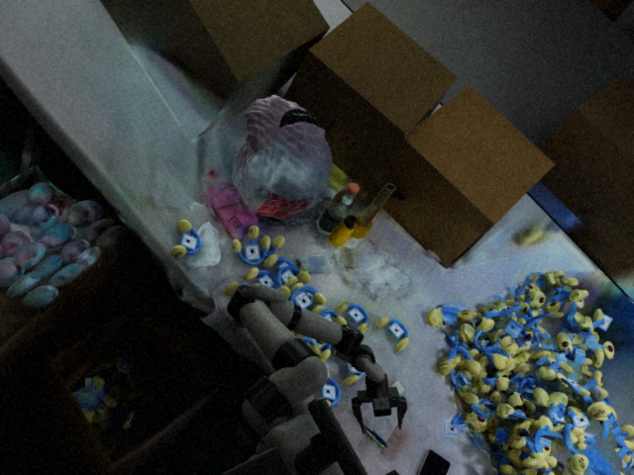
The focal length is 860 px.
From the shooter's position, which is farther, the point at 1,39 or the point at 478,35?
the point at 478,35

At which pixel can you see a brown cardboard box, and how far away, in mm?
[473, 144], 2662 mm

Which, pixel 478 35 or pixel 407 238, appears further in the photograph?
pixel 478 35

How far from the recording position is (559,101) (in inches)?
134.86

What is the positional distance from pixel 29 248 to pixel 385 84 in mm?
1169

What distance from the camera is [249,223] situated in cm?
251.7

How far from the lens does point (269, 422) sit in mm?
1750

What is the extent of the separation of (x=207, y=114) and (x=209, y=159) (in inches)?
5.51

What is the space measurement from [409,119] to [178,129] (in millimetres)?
708

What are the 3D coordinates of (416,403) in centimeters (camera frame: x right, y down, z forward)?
(28.5, 47.5, 244.7)

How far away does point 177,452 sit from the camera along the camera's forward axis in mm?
2838

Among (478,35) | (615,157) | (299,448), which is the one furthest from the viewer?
(478,35)

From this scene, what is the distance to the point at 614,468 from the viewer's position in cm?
250.1

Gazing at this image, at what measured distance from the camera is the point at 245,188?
2464mm

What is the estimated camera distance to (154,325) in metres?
2.656

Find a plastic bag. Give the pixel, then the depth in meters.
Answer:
[276, 160], 2.375 meters

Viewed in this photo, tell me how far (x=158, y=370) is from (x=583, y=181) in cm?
159.8

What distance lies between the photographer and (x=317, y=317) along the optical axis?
2.070 metres

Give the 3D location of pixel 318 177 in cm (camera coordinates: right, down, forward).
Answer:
(0.4, -17.0, 243.0)

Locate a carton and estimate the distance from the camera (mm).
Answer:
(365, 94), 2576 mm
